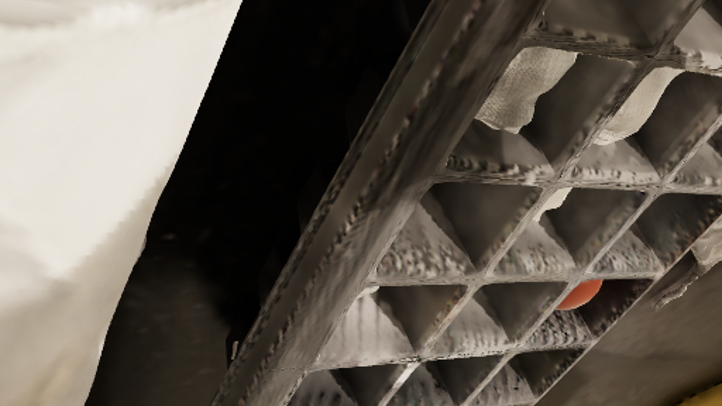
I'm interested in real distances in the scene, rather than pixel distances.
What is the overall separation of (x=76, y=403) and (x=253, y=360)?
40 millimetres

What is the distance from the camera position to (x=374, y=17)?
0.15 m

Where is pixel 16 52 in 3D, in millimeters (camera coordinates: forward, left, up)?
(63, 26, 11)

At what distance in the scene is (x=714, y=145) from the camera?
0.17 m

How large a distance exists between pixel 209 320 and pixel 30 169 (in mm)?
142

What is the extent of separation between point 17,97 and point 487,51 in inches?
2.54

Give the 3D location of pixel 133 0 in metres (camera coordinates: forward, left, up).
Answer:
(0.068, 0.018, 0.016)

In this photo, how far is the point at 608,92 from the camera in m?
0.13

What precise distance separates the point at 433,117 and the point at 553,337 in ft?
0.31

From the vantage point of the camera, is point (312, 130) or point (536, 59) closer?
point (536, 59)

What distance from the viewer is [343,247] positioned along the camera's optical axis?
0.14m

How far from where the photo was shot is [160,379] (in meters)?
0.22

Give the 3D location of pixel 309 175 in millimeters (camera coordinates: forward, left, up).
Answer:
(181, 11, 6)

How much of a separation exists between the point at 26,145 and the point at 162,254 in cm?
11.6

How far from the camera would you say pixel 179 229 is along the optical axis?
0.18 m

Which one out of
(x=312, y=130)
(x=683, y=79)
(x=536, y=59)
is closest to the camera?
(x=536, y=59)

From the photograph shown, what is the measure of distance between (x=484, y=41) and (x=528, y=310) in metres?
0.09

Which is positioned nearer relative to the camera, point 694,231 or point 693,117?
point 693,117

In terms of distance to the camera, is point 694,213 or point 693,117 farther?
point 694,213

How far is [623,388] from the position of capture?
35.8 cm

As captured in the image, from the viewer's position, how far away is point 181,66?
0.257ft

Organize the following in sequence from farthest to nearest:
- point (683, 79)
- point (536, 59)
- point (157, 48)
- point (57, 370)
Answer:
point (683, 79)
point (536, 59)
point (57, 370)
point (157, 48)

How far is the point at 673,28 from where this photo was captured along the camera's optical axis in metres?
0.12
